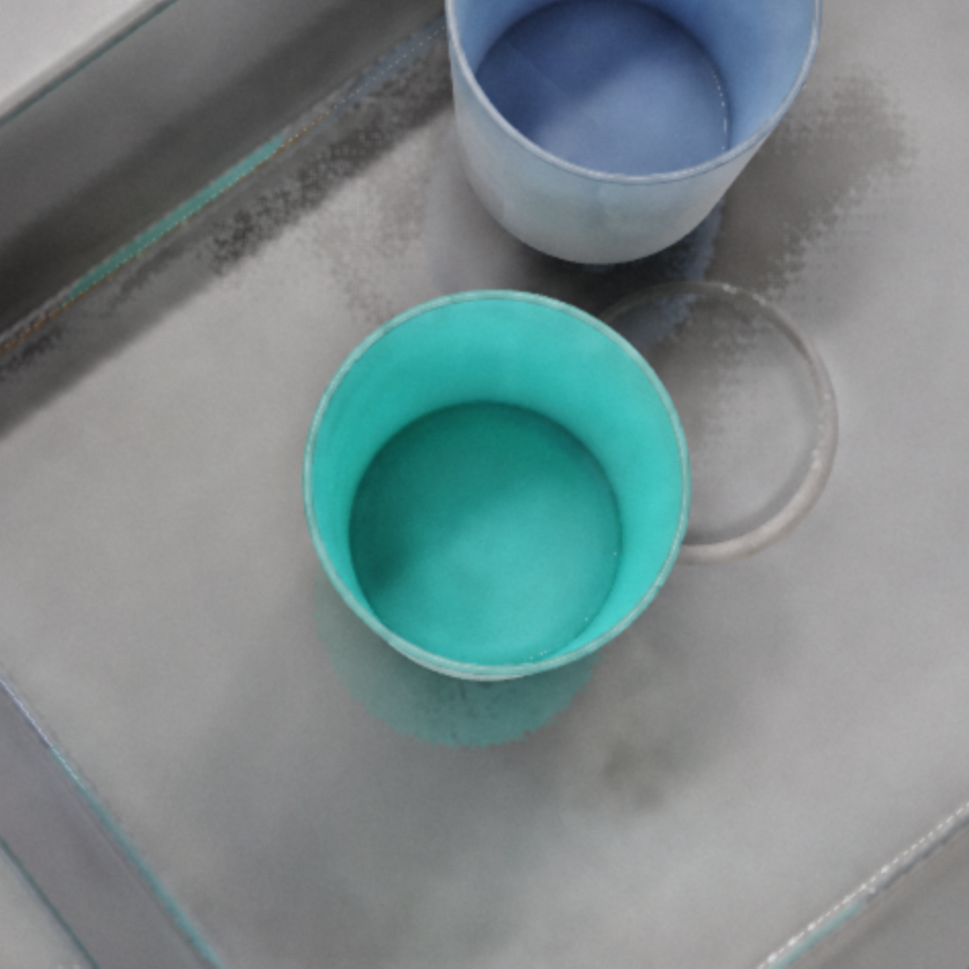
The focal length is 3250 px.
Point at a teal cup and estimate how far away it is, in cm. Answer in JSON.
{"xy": [431, 476], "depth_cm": 47.0}
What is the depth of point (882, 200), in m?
0.481
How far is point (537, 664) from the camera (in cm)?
40.3
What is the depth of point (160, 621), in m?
0.467
